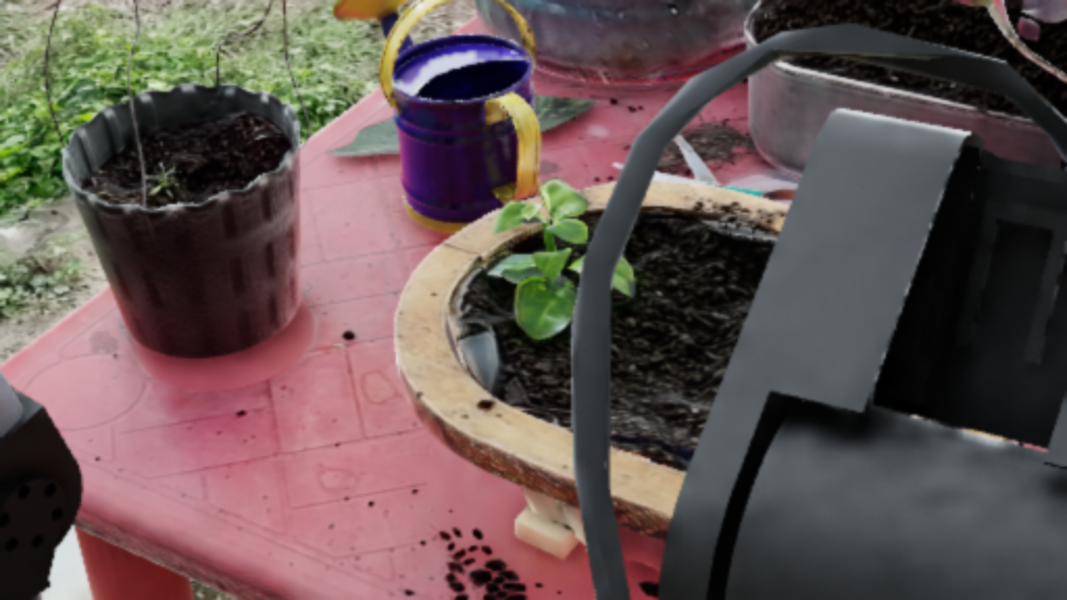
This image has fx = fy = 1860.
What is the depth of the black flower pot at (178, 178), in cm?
103.8
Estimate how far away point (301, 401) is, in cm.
102.5
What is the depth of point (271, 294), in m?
1.054
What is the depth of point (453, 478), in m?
0.963
